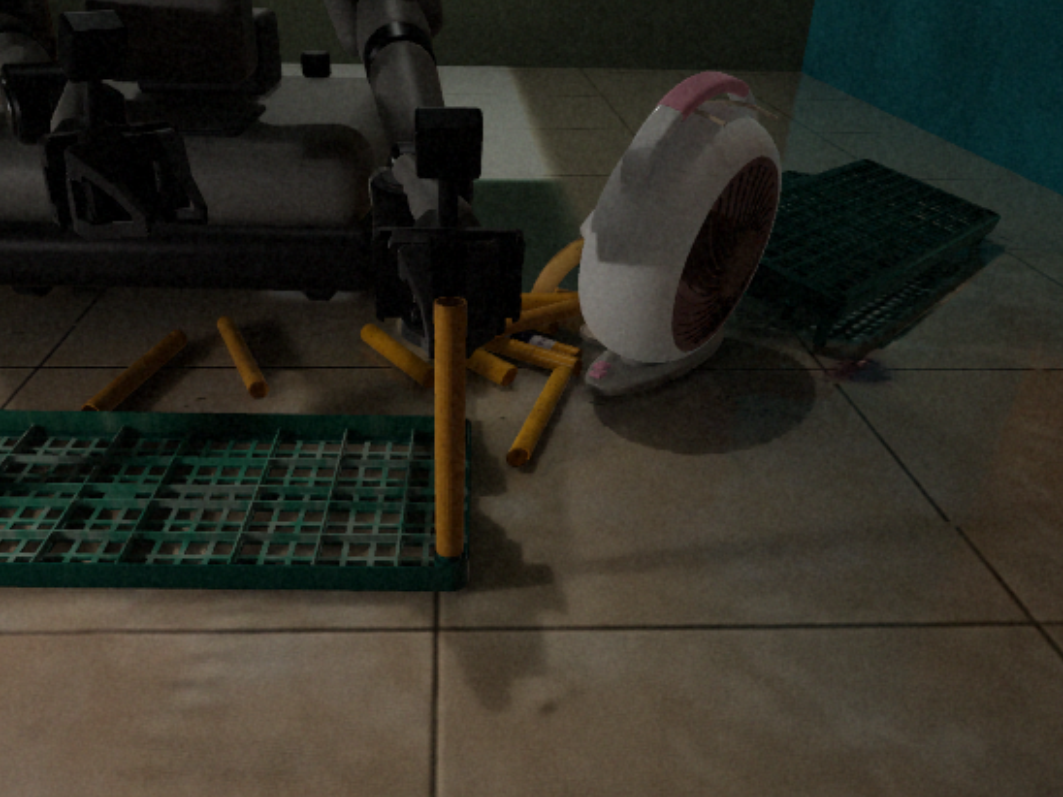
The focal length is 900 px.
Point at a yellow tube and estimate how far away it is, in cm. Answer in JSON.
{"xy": [445, 353], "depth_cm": 54.5}
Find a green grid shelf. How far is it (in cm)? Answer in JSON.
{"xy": [899, 183], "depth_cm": 134.8}
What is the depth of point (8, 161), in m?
0.91
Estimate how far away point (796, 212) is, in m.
1.17
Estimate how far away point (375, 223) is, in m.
0.69
